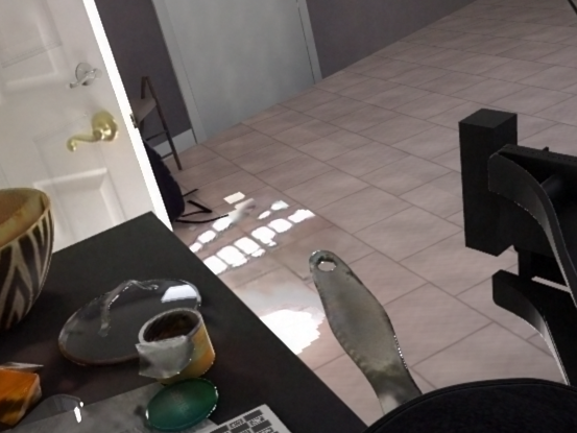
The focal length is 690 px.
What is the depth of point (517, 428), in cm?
24.9
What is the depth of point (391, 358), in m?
0.35
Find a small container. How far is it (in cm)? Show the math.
Location: (188, 347)
Endpoints: (138, 353), (208, 337)
Size in pixels = sqrt((208 - 138)^2 + (353 - 337)^2) = 72 px
True size: about 9.1 cm
Depth = focal length * true size / size in pixels = 690 * 9.1 / 72 = 87.2 cm
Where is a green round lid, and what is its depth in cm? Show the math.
Location: (176, 411)
Endpoints: (146, 416), (216, 393)
Size in pixels = sqrt((216 - 146)^2 + (416 - 393)^2) = 74 px
True size: about 8.7 cm
Depth = focal length * true size / size in pixels = 690 * 8.7 / 74 = 81.1 cm
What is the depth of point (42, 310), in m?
1.11
